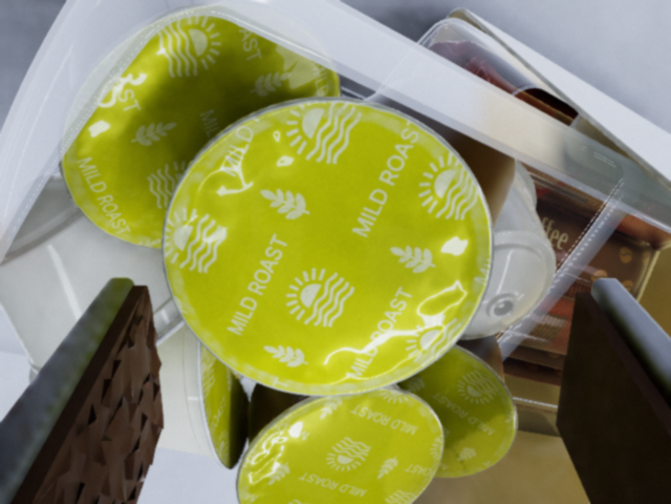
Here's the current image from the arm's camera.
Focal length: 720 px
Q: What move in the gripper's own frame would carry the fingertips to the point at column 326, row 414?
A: left by 0.6 centimetres, down by 4.1 centimetres, forward by 4.0 centimetres
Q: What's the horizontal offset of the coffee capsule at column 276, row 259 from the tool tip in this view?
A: left by 1.3 centimetres
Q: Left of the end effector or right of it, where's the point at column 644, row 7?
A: right
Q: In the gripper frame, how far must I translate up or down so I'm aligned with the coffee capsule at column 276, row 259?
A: up by 1.3 centimetres
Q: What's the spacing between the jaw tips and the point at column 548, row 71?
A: 15.7 centimetres
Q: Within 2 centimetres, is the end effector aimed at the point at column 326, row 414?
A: no
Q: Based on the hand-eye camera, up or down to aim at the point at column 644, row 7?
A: up
